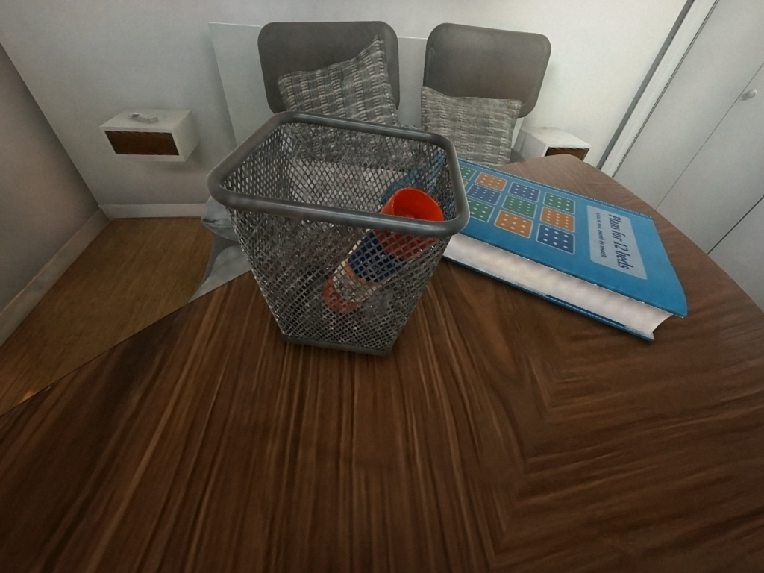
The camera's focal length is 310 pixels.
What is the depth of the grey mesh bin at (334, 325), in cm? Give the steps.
Real span ≈ 13.3 cm
Edge pixels: (314, 346), (350, 118)
Apparent span = √((350 - 314)² + (346 - 118)²) = 231 px
Depth = focal length · real span / apparent span = 310 · 13.3 / 231 = 17.8 cm
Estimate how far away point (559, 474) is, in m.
0.159
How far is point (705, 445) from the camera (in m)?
0.181
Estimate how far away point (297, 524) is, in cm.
13.1
